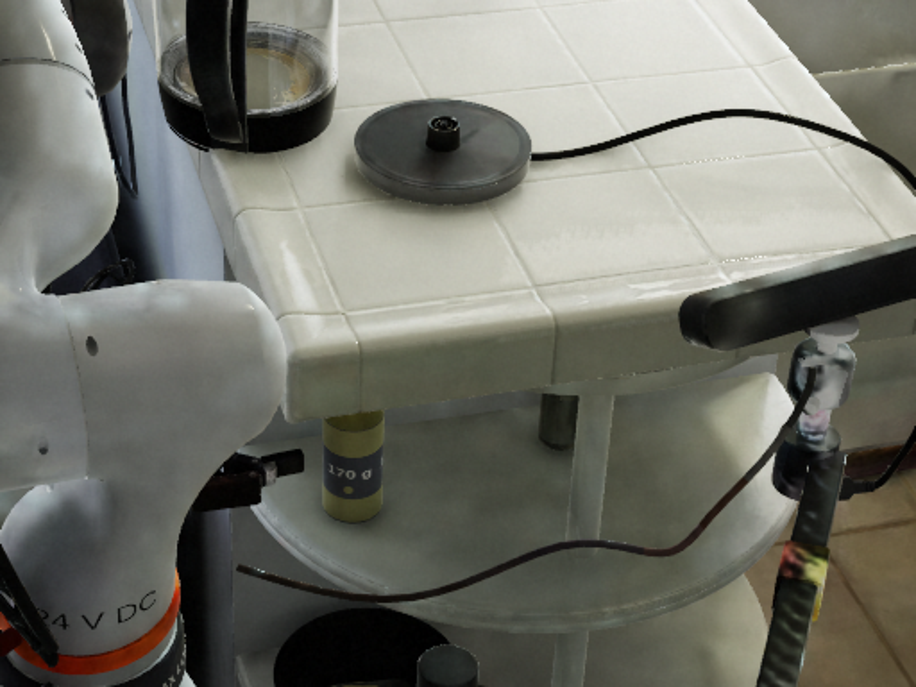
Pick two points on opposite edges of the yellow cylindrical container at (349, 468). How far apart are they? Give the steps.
Actual size ≈ 5.4 cm
Endpoints: (322, 468), (382, 468)
Apparent size = 382 - 322 = 60 px
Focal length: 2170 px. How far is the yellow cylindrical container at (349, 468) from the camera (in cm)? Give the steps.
Distance = focal length × actual size / apparent size = 2170 × 5.4 / 60 = 195.3 cm
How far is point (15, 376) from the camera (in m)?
1.212
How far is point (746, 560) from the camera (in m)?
1.945
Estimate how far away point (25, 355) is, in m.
1.217
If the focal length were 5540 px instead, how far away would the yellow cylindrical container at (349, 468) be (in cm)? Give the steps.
Distance = focal length × actual size / apparent size = 5540 × 5.4 / 60 = 498.6 cm
